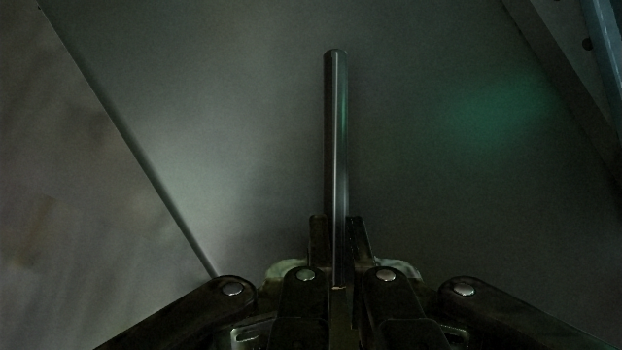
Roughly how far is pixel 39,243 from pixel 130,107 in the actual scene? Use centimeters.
103.0cm.
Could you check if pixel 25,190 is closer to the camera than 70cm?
No.
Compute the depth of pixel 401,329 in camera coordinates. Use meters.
0.080m.
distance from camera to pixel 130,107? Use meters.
0.162m.
